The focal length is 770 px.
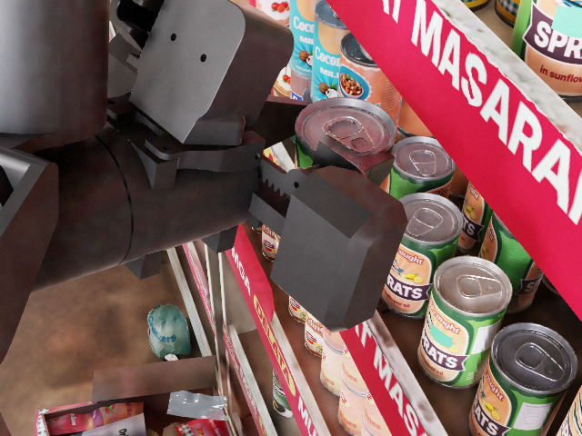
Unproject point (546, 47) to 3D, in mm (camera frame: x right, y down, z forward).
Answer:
(117, -78, 352)

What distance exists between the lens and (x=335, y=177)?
0.309 m

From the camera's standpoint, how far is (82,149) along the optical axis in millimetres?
289

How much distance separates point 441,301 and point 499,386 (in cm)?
6.8

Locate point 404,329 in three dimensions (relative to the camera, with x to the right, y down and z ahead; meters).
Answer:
(0.090, 0.088, 0.610)

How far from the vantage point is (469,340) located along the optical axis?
1.735ft

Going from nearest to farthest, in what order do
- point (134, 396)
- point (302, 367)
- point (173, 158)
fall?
point (173, 158)
point (302, 367)
point (134, 396)

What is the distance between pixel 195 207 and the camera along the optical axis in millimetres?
315

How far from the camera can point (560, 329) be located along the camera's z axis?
0.613 meters

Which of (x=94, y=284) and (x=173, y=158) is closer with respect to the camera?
(x=173, y=158)

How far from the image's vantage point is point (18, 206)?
227mm

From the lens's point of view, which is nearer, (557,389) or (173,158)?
(173,158)

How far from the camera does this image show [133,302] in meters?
1.802

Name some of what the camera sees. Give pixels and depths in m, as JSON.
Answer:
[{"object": "green fish can", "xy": [459, 357], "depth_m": 0.544}]

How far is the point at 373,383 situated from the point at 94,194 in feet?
1.198

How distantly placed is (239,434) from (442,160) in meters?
0.929

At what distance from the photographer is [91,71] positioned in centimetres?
25.5

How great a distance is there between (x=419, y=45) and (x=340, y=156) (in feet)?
0.314
